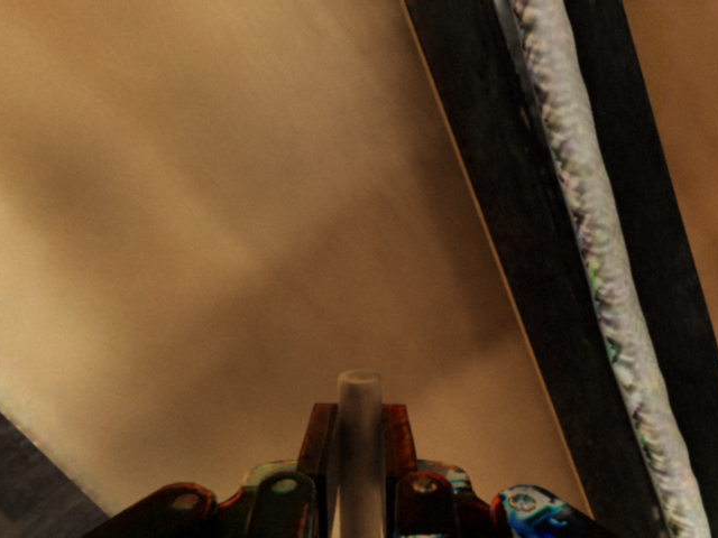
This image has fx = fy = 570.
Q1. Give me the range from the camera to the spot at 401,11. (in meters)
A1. 0.236 m

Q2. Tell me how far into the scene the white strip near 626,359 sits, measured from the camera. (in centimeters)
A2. 20.2 cm

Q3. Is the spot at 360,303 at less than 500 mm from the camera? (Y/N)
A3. Y

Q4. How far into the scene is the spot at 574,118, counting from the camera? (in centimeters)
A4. 18.0 cm

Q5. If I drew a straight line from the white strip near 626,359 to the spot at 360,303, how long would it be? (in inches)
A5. 4.5 in

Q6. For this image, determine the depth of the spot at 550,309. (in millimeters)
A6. 206 mm

